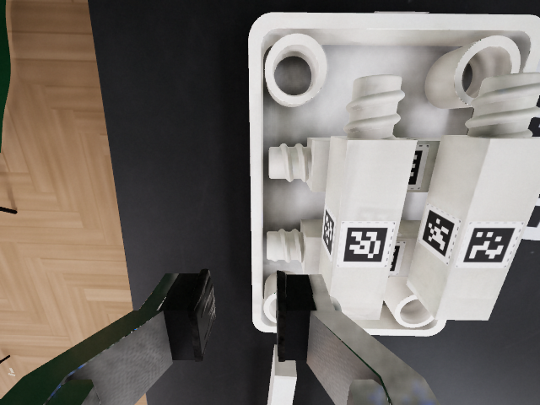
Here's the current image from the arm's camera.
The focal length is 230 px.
Q1. Tell me the distance between the camera and the spot at pixel (464, 118).
A1. I'd say 14.8 centimeters.

Q2. How far does the white desk leg at (467, 273) lie from the point of view of this shot?
A2. It's 11.8 centimeters away.

Q3. The spot at pixel (360, 16) — depth?
A3. It's about 11.0 centimeters away.

Q4. How far away from the viewer does the spot at pixel (241, 103) sit?
A4. Roughly 15.3 centimeters.

Q5. From where the camera stands, is the spot at pixel (490, 159) or the spot at pixel (95, 298) closer?
A5. Looks like the spot at pixel (490, 159).

Q6. What's the camera depth reading for the spot at pixel (39, 84)?
A6. I'd say 81.7 centimeters.

Q7. How much is the distance from the spot at pixel (241, 103) to the white desk leg at (467, 273)?
A7. I'd say 16.5 centimeters.

